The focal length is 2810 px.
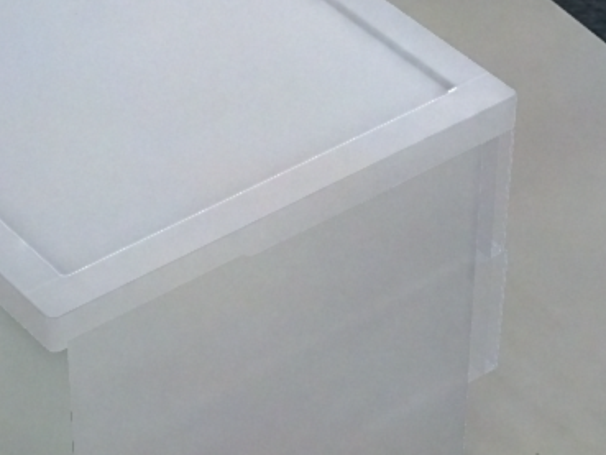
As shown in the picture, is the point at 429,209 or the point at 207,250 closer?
the point at 207,250

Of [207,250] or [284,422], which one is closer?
[207,250]

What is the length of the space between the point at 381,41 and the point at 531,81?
0.384 meters

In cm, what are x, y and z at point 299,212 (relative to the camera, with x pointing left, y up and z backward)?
(0.1, 0.6, -117.6)

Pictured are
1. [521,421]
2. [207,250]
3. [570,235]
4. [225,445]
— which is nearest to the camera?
[207,250]

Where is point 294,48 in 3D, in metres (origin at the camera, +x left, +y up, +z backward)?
(0.004, 0.080, -1.261)

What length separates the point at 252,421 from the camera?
4.036 ft

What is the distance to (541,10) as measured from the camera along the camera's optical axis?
169.2 cm

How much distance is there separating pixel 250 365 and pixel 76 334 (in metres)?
0.109

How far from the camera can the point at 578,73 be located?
5.392 feet

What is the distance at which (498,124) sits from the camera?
1.233 meters

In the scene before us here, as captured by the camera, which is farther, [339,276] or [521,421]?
[521,421]

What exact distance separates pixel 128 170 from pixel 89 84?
0.210 feet

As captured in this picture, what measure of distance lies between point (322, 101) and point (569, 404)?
272 millimetres

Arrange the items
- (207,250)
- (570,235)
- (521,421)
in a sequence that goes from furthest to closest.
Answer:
1. (570,235)
2. (521,421)
3. (207,250)

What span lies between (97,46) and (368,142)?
0.140 m

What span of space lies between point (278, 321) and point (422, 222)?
8.2cm

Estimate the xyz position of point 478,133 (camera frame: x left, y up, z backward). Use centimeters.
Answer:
(-7.7, 4.1, -122.8)

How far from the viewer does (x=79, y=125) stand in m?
1.215

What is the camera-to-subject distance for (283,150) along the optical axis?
47.39 inches

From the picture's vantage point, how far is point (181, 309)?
1.159 m

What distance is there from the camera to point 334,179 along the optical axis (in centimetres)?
118.3

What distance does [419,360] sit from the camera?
4.228 ft
